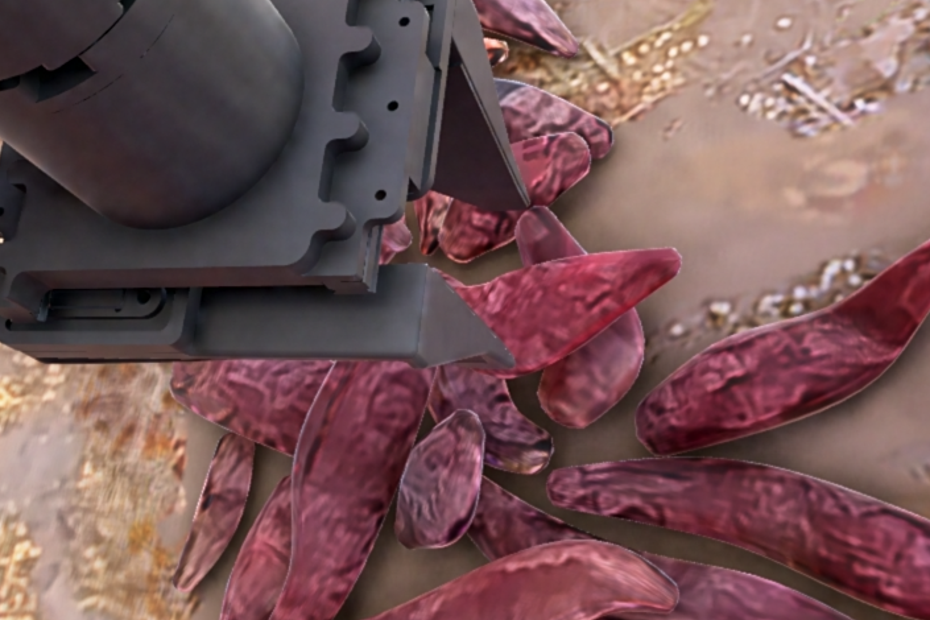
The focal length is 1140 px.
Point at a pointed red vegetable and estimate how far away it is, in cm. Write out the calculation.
Pixel: (752, 380)
Opposite edges: (839, 300), (877, 378)
Span in pixels = √((877 - 839)² + (378 - 300)²) = 87 px
True span ≈ 2.4 cm
Distance = focal length × true span / span in pixels = 1140 × 2.4 / 87 = 31.4 cm
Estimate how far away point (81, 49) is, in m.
0.181
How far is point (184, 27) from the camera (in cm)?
19.3
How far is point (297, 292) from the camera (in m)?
0.245
